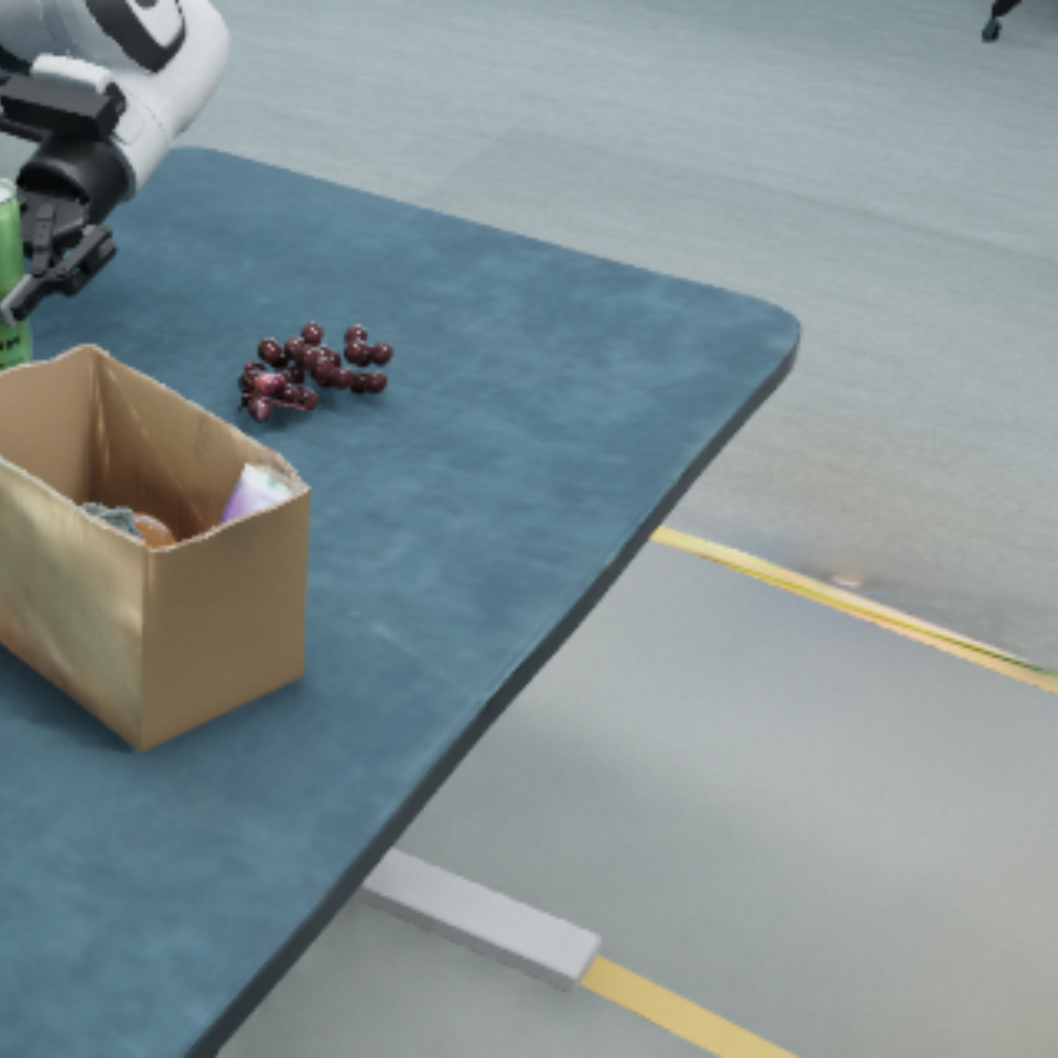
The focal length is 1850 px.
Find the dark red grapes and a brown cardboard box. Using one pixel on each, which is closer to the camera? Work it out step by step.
Dark red grapes: at (269, 352), depth: about 151.5 cm
Brown cardboard box: at (173, 649), depth: about 114.6 cm
Comparison: 114.6 < 151.5
Answer: brown cardboard box
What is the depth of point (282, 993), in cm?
198.0
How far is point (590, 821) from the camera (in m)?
2.218
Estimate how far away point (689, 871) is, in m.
2.156
